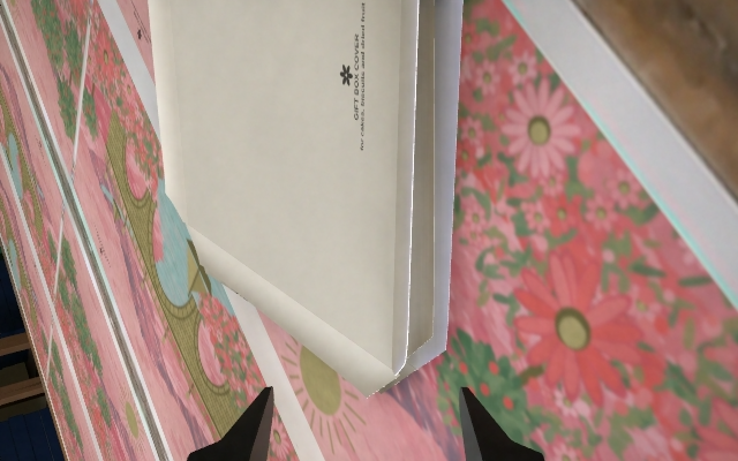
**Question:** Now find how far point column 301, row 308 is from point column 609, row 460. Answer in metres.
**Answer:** Approx. 0.142 m.

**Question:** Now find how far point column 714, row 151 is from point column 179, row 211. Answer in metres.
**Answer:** Approx. 0.293 m.

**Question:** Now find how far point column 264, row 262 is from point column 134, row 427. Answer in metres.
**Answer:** Approx. 0.368 m.

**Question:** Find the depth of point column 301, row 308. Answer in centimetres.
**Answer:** Approx. 28.4 cm.

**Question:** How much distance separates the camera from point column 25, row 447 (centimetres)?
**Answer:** Approx. 181.0 cm.

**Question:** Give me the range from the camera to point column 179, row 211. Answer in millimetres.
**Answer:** Approx. 377 mm.

